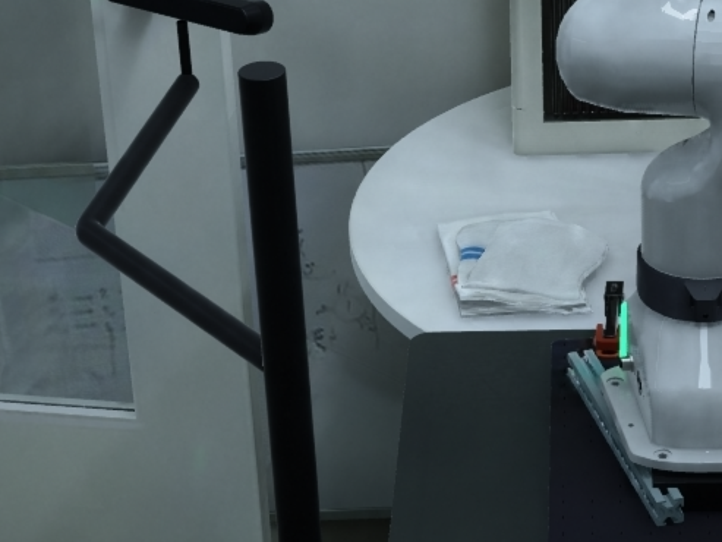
Between the white towel at pixel [544, 249] and the spot at pixel [585, 516], the lens is nearest to the spot at pixel [585, 516].
From where the picture was taken, the white towels at pixel [505, 302] is about 9.7 feet away.
Measured from the camera, the spot at pixel [703, 116] is 7.5 feet away.
As for the spot at pixel [19, 413] and the spot at pixel [399, 274], the farther away is the spot at pixel [19, 413].
The spot at pixel [626, 199] is at a depth of 10.4 feet.
Looking through the camera, the spot at pixel [161, 318] is about 11.5 feet away.
In camera coordinates, the spot at pixel [574, 336] has a depth of 8.6 feet.
